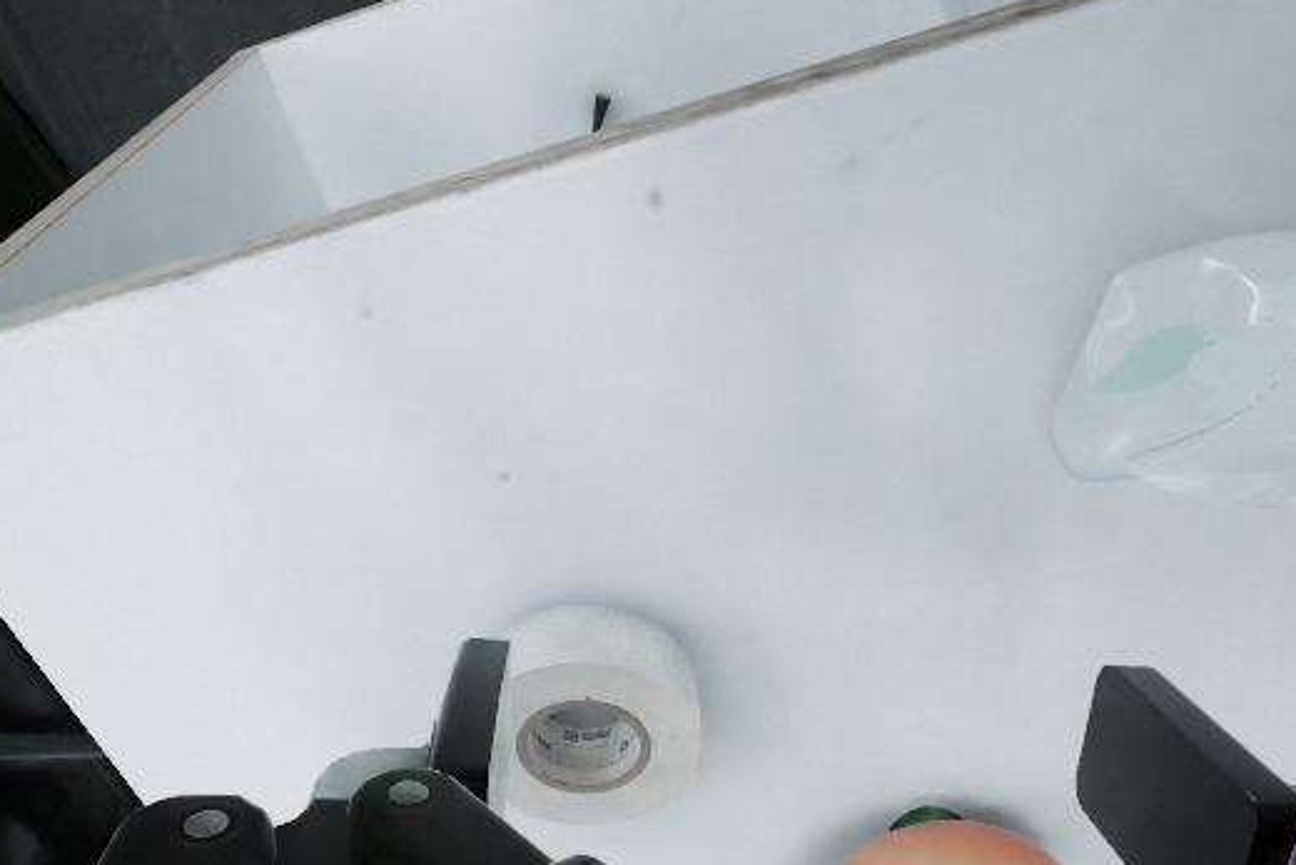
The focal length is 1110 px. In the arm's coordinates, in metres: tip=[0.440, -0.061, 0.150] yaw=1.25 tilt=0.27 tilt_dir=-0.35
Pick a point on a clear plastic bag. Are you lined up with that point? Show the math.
Clear plastic bag: at (1205, 415)
Going straight down, the gripper lands at: (737, 424)
Error right in the image ≈ 0.081 m
Error up in the image ≈ 0.016 m
Image right, in the arm's axes = (cos(yaw), sin(yaw)) = (cos(1.25), sin(1.25)) = (0.315, 0.949)
Image up, in the arm's axes = (-sin(yaw), cos(yaw)) = (-0.949, 0.315)
Move = error right × image right + error up × image up = 0.081 × (0.315, 0.949) + 0.016 × (-0.949, 0.315) = (0.010, 0.082) m
New position = tip + move = (0.440, -0.061) + (0.010, 0.082) = (0.450, 0.021) m
Distance to move = √(0.010² + 0.082²) = 0.083 m
Lined up (within 0.02 m)? 0.083 ≥ 0.02, so no
